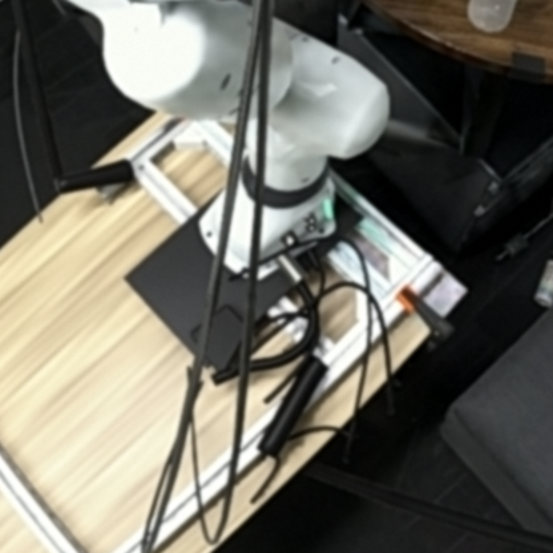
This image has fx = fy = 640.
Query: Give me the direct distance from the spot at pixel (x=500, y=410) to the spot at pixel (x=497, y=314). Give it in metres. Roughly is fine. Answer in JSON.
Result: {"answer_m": 0.5}
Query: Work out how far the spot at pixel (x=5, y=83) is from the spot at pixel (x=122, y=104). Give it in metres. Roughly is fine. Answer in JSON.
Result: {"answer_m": 0.5}
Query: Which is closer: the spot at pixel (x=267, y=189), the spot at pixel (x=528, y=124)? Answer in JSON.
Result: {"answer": "spot at pixel (x=267, y=189)"}
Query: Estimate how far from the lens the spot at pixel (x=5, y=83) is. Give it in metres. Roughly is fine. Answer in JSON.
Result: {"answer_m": 2.1}
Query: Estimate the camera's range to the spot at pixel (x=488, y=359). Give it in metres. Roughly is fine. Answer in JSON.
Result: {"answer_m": 1.7}
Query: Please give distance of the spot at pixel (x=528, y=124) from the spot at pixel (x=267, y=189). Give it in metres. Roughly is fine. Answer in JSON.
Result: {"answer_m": 0.7}
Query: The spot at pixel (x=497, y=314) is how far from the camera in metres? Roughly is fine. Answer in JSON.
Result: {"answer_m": 1.8}
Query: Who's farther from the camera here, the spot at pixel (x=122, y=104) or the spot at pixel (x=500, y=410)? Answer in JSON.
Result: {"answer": "spot at pixel (x=122, y=104)"}
